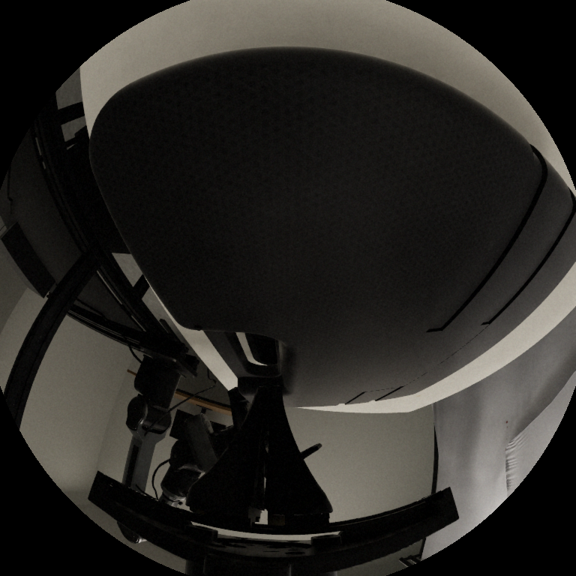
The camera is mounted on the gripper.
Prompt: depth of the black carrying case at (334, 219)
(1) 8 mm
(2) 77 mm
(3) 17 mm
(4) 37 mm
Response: 4

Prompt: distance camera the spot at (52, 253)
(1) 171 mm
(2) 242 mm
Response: 2

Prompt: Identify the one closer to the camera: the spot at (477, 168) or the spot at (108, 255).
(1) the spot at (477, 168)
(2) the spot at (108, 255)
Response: 1

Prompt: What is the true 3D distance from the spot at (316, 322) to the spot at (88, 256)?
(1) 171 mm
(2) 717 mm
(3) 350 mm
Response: 3

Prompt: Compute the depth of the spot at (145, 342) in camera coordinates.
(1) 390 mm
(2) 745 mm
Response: 1

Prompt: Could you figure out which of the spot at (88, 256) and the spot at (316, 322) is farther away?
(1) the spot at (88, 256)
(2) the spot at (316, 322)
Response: 1

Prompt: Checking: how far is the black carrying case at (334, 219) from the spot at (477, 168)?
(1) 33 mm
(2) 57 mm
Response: 1

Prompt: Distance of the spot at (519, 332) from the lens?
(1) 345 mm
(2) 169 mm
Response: 2

